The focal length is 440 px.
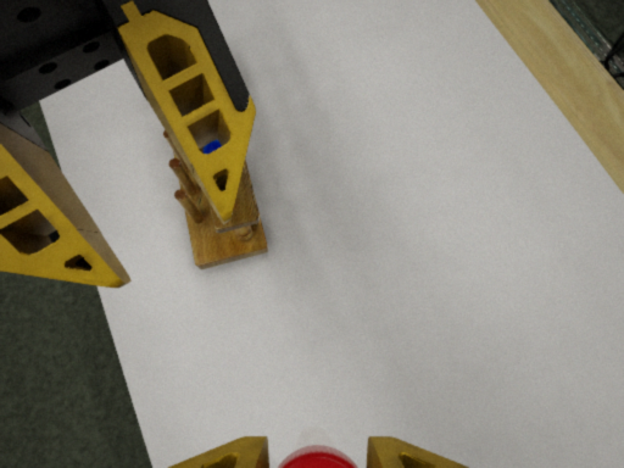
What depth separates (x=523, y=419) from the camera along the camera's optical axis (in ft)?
1.201

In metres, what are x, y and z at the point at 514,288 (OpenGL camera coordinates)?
(0.187, -0.050, -0.404)

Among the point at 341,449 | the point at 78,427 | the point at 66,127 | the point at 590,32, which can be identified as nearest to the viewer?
the point at 341,449

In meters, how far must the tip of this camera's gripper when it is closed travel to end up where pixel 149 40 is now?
0.111

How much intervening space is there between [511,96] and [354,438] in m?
0.381

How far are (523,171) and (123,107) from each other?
0.423m

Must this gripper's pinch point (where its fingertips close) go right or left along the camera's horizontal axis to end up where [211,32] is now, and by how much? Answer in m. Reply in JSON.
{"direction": "left", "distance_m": 0.029}

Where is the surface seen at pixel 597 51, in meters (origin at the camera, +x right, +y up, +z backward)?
(0.771, 0.492, -1.184)

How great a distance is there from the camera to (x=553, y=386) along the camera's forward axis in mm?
375

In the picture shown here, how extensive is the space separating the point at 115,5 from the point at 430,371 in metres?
0.356

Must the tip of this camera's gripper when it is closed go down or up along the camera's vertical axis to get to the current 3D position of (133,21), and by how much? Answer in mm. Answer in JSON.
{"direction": "up", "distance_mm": 102}

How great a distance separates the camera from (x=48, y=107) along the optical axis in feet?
1.545

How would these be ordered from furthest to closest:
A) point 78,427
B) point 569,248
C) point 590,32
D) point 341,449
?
point 590,32
point 78,427
point 569,248
point 341,449

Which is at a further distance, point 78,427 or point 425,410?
point 78,427

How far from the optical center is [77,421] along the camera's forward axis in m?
0.923

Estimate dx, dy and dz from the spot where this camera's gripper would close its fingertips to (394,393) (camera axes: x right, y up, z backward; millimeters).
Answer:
(69, -90, -285)

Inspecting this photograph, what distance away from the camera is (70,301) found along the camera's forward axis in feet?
3.303

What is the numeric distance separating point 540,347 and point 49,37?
0.410 m

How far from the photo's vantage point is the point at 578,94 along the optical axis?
1.635 feet

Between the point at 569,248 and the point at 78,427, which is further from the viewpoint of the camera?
the point at 78,427

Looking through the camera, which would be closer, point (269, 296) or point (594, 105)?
point (269, 296)

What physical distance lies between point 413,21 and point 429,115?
127mm

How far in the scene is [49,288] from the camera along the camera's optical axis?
101.7cm

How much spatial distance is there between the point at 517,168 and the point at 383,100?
15.5cm

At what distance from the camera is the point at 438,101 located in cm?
47.3

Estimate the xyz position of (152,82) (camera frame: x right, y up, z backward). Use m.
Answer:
(-0.044, 0.042, -0.121)

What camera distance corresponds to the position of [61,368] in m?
0.958
